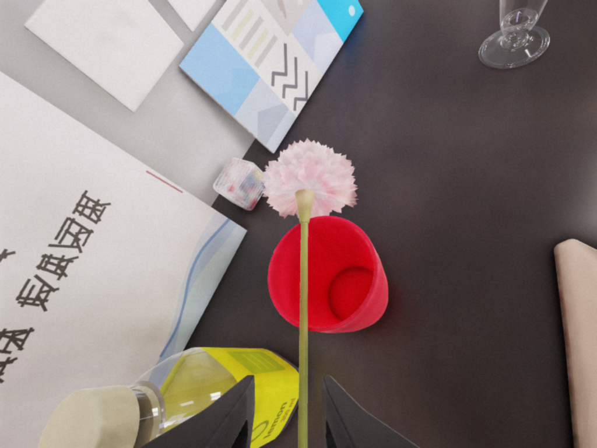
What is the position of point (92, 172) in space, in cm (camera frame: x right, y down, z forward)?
(-15.0, -3.8, 20.4)

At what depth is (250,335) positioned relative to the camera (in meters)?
0.275

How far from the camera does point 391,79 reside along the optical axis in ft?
1.076

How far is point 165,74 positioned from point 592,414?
410mm

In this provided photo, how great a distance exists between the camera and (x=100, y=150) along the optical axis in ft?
0.674

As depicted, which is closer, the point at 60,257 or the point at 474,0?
the point at 60,257

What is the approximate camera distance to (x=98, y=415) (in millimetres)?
107

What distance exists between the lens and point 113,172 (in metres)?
0.215

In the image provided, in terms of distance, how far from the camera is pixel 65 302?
0.206 meters

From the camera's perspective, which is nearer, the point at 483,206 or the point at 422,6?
the point at 483,206

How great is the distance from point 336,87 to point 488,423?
1.193 feet

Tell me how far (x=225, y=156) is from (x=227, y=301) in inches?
7.24

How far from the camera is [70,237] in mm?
201

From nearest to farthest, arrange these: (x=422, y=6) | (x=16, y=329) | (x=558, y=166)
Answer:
(x=16, y=329) → (x=558, y=166) → (x=422, y=6)

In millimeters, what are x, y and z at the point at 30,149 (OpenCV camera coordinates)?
(-169, -47, 176)

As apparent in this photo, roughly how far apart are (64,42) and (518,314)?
38.9 centimetres

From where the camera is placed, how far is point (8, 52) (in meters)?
0.198
